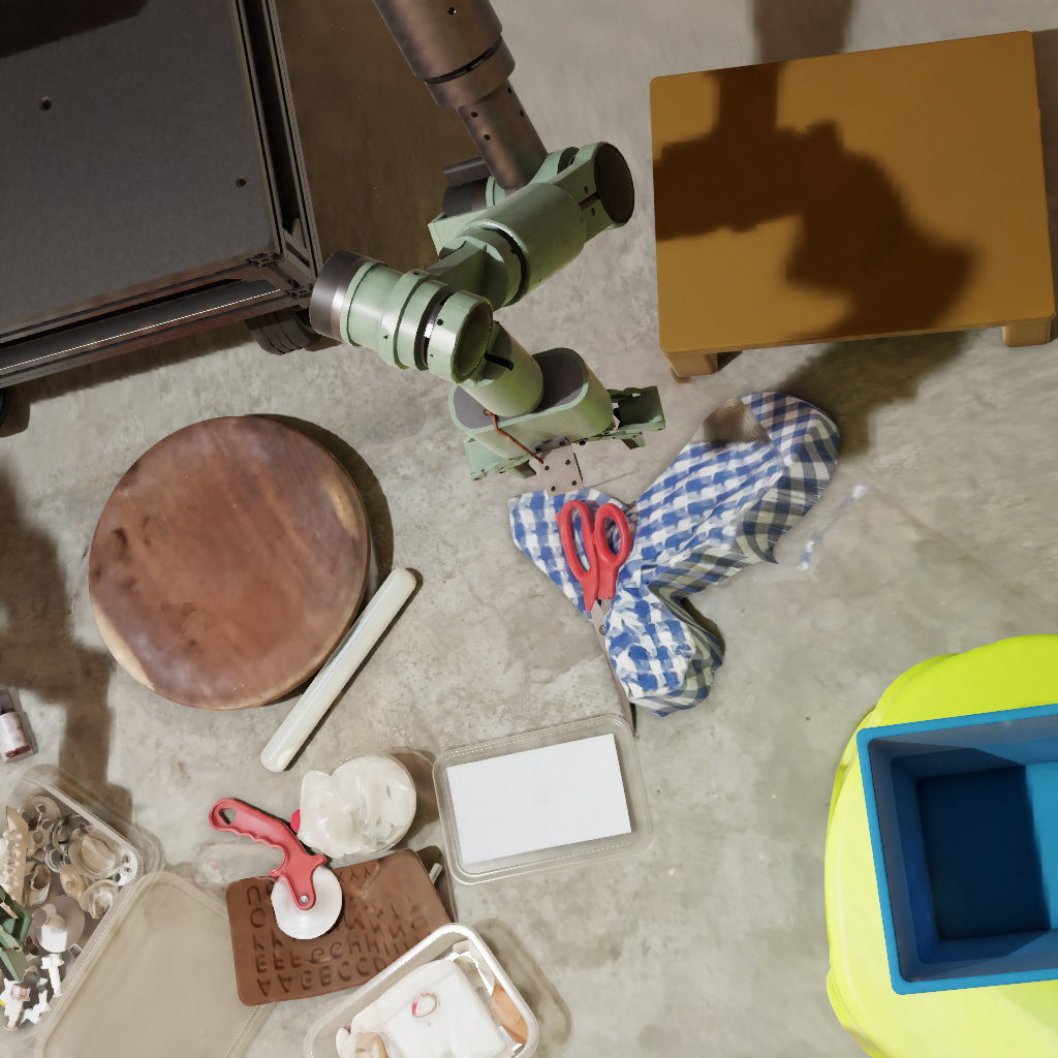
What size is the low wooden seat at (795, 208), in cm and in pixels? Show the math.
True size ≈ 34.2 cm
Edges: (655, 221), (1045, 186)
Apparent size = √((1045 − 655)² + (221 − 186)²) = 392 px
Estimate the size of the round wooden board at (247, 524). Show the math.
True size ≈ 28.3 cm
Edges: (162, 696), (295, 429)
Apparent size = √((295 − 162)² + (696 − 429)²) = 298 px
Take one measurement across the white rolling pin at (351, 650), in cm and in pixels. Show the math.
True size ≈ 22.7 cm
Edges: (267, 768), (408, 572)
Apparent size = √((408 − 267)² + (768 − 572)²) = 241 px
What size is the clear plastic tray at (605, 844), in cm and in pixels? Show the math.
True size ≈ 19.3 cm
Edges: (440, 821), (641, 779)
Apparent size = √((641 − 440)² + (821 − 779)²) = 205 px
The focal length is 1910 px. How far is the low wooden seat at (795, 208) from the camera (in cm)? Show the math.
Distance from the camera = focal length × true size / apparent size = 1910 × 34.2 / 392 = 166.6 cm
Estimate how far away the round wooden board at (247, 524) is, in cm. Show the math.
Distance from the camera = focal length × true size / apparent size = 1910 × 28.3 / 298 = 181.4 cm
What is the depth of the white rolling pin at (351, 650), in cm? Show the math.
Distance from the camera = focal length × true size / apparent size = 1910 × 22.7 / 241 = 179.9 cm
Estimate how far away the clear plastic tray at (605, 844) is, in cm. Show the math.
Distance from the camera = focal length × true size / apparent size = 1910 × 19.3 / 205 = 179.8 cm
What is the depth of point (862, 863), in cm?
132.8
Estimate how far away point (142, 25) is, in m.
1.585
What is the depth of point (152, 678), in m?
1.820
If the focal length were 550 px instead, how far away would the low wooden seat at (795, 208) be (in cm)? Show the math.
Distance from the camera = focal length × true size / apparent size = 550 × 34.2 / 392 = 48.0 cm
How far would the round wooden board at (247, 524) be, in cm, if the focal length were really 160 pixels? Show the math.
Distance from the camera = focal length × true size / apparent size = 160 × 28.3 / 298 = 15.2 cm
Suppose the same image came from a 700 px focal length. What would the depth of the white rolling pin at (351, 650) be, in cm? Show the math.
Distance from the camera = focal length × true size / apparent size = 700 × 22.7 / 241 = 65.9 cm
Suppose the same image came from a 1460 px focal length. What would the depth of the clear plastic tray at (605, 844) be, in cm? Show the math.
Distance from the camera = focal length × true size / apparent size = 1460 × 19.3 / 205 = 137.5 cm
